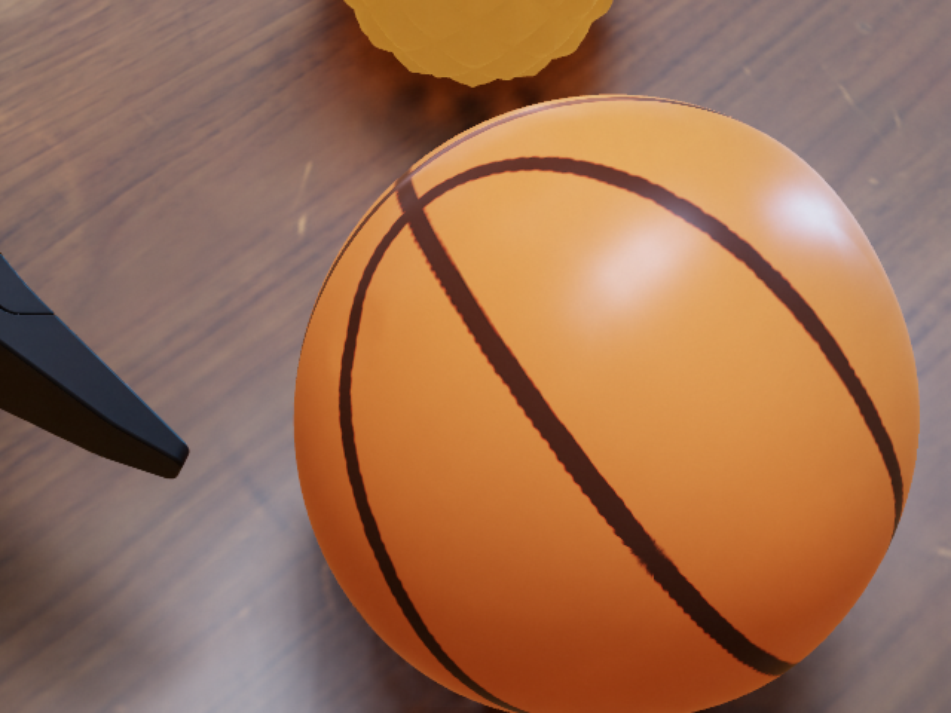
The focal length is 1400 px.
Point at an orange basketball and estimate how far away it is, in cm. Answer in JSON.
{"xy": [577, 474], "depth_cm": 21.2}
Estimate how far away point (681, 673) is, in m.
0.230
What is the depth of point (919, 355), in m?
0.348
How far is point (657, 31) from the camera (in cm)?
40.0
